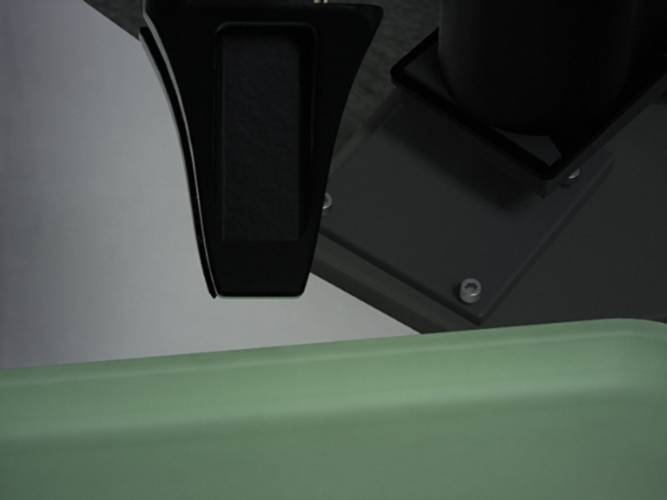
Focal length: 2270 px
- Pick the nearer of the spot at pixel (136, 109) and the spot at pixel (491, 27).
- the spot at pixel (491, 27)
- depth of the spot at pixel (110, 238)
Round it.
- 90 centimetres
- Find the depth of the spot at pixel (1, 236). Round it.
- 90 centimetres
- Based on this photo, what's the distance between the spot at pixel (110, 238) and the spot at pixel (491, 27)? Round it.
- 19 centimetres
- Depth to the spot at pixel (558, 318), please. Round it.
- 87 centimetres
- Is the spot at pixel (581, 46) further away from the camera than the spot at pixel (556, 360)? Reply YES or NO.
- YES
